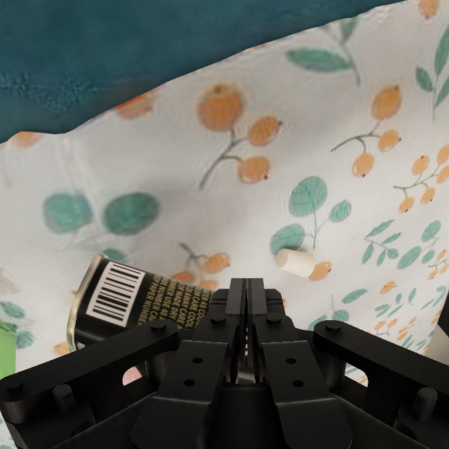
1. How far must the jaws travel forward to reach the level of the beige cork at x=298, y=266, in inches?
around 5.0in
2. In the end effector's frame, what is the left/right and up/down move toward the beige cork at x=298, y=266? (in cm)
right by 3.9cm and down by 2.7cm
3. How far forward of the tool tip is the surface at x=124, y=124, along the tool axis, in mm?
around 47mm
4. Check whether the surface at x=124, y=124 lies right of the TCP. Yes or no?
no
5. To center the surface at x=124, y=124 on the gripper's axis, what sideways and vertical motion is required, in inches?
left by 2.6in and up by 3.1in
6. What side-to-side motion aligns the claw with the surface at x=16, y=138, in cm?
left by 12.0cm
